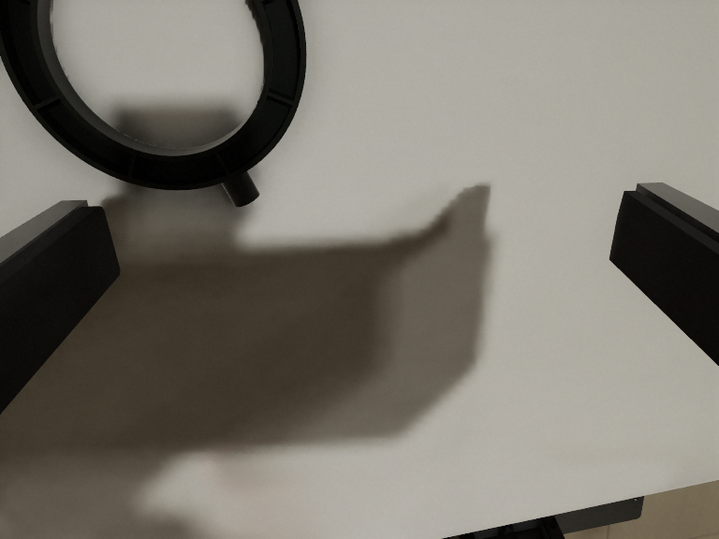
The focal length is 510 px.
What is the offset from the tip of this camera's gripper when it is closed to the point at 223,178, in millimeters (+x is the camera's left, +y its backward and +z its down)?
(32, -34, -15)

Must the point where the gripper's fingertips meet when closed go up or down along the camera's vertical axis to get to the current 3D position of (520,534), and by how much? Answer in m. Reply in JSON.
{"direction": "down", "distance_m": 0.399}

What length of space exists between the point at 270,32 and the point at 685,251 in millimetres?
85

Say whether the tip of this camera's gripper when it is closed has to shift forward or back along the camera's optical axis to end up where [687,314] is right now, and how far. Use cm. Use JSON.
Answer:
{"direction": "back", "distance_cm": 1.8}

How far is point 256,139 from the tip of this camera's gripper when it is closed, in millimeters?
49

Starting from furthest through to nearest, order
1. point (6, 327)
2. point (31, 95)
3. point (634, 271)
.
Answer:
point (31, 95) → point (634, 271) → point (6, 327)

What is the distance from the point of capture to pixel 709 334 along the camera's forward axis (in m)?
0.062

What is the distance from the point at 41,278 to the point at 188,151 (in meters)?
0.060

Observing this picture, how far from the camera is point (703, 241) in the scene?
0.063m

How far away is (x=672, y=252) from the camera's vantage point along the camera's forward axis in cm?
6.8

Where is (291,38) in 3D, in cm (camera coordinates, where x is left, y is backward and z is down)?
(1.4, -10.9, -4.9)

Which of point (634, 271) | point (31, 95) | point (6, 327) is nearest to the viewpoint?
point (6, 327)

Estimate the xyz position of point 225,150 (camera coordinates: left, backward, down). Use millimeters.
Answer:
(31, -119, -28)

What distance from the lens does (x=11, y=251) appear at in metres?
0.064

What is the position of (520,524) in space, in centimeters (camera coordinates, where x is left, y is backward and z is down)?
(-23.6, -75.0, 37.6)

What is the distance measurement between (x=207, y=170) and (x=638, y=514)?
3.294 feet

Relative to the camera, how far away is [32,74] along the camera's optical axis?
0.107 meters

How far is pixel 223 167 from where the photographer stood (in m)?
0.117

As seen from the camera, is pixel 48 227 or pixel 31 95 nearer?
pixel 48 227

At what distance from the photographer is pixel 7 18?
101 millimetres

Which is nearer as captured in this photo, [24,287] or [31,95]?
[24,287]

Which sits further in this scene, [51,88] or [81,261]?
[51,88]

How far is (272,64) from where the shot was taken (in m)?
0.107

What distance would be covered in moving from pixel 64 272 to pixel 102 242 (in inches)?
0.46

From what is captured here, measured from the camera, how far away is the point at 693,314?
2.54 inches
